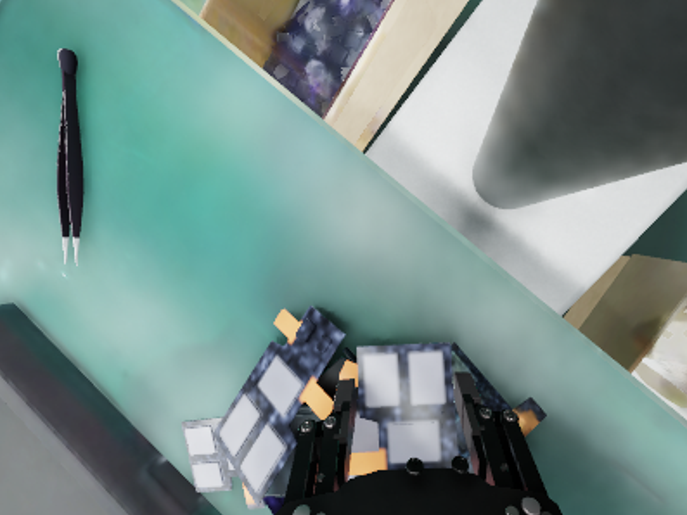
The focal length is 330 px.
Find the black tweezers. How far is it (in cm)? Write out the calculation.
Location: (75, 177)
Edges: (70, 50), (70, 231)
Size in pixels = 231 - 50 = 181 px
True size ~ 12.0 cm
Distance = focal length * true size / size in pixels = 330 * 12.0 / 181 = 21.9 cm
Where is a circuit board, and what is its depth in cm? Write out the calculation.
Location: (258, 406)
Edges: (240, 479), (328, 320)
Size in pixels = sqrt((328 - 240)**2 + (479 - 320)**2) = 182 px
True size ~ 9.5 cm
Distance = focal length * true size / size in pixels = 330 * 9.5 / 182 = 17.2 cm
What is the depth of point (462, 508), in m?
0.10
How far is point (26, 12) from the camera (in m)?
0.23
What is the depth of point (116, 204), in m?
0.22
